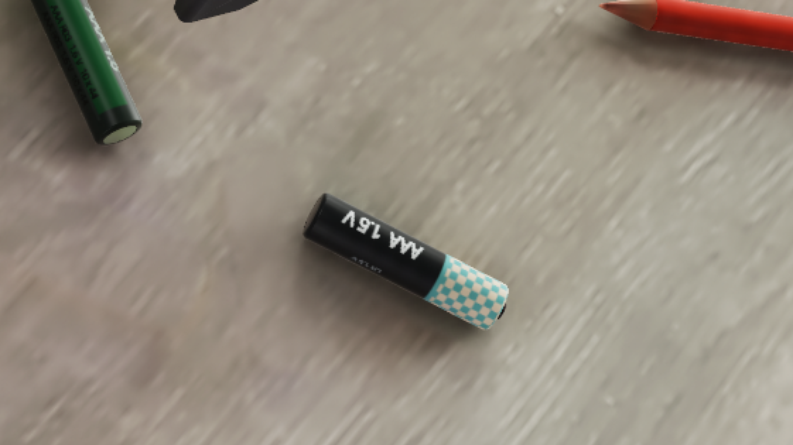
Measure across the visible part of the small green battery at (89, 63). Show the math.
Real span ≈ 1.0 cm
Endpoints: (64, 76), (111, 54)
Span in the image = sqrt((111 - 64)^2 + (76 - 54)^2) = 52 px
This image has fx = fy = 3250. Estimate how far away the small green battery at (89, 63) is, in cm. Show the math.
Depth = focal length * real span / span in the image = 3250 * 1.0 / 52 = 62.5 cm
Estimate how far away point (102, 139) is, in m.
0.64
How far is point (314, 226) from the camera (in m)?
0.65
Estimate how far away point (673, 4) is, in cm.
71.3
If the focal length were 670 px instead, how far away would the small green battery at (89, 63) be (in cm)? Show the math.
Depth = focal length * real span / span in the image = 670 * 1.0 / 52 = 12.9 cm
